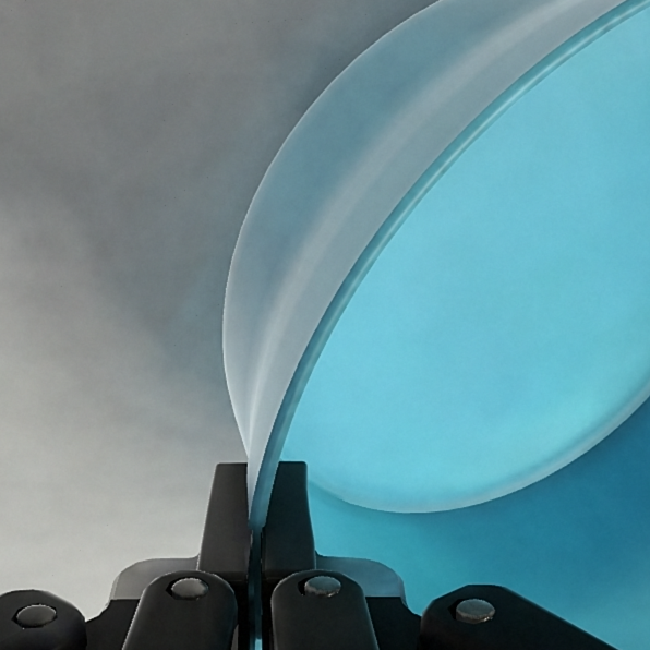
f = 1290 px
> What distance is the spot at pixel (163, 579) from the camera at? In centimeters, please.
16.4 centimetres
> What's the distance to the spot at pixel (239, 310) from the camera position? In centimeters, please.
22.8 centimetres
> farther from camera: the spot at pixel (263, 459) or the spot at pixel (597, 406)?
the spot at pixel (597, 406)
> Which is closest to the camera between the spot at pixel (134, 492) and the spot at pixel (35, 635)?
the spot at pixel (35, 635)
